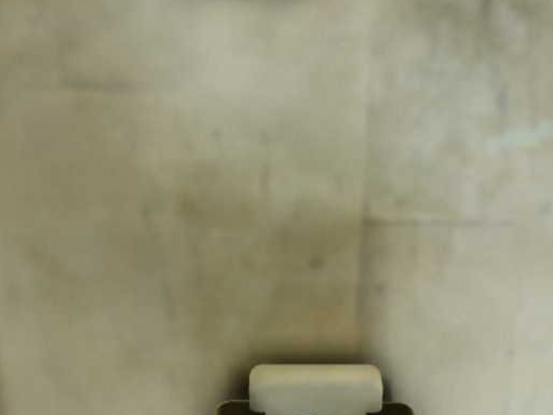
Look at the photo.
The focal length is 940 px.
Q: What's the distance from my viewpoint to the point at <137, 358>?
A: 5.6 in
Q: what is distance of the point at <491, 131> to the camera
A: 5.1 in
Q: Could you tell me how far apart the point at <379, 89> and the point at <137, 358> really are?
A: 2.1 in
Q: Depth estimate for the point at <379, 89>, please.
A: 5.0 in
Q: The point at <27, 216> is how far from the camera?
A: 5.3 in
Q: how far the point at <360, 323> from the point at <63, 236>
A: 1.8 in
